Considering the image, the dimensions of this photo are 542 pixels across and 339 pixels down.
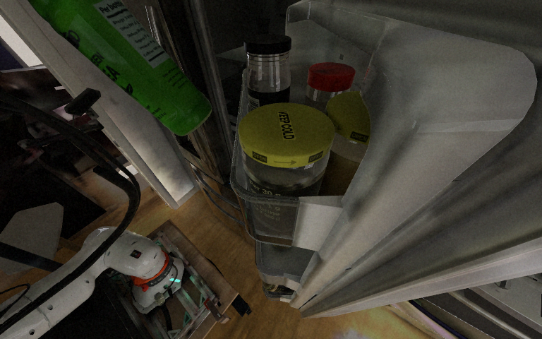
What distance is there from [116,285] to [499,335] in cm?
181.1

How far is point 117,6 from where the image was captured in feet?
0.511

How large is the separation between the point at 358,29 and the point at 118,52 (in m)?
0.216

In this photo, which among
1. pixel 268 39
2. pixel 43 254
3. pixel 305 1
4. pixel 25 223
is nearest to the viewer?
pixel 268 39

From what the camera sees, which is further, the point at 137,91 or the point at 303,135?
the point at 137,91

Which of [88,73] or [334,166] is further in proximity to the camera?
[88,73]

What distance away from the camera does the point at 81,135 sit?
4.39 inches

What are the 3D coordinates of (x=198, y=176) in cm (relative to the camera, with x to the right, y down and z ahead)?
(-51.0, 5.2, 119.9)

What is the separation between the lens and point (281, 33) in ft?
3.323

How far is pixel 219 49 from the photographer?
912 millimetres

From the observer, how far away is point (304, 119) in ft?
0.491

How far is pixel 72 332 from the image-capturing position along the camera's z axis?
595 mm

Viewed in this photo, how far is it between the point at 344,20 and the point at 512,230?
19.4 cm

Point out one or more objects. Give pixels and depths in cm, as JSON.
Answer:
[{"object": "green bottle", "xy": [101, 33], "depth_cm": 15.0}]

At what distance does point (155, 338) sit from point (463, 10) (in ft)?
3.585

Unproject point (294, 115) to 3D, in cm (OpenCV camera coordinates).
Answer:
(2.2, -4.9, 15.5)

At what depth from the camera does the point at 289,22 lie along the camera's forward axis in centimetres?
30.1

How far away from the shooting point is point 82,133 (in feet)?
0.366
